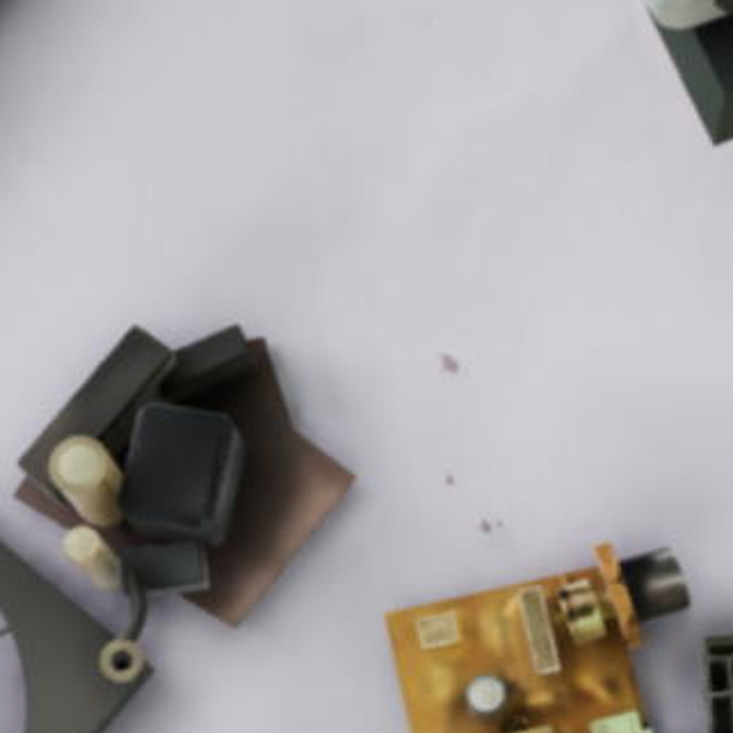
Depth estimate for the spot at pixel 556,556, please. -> 699 millimetres
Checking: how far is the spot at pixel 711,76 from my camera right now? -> 460 millimetres
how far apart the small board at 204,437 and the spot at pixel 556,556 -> 107 millimetres
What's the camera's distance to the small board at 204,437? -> 682 millimetres
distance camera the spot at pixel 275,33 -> 754 millimetres
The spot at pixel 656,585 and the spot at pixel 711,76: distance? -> 236 millimetres
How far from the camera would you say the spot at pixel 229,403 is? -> 716 millimetres
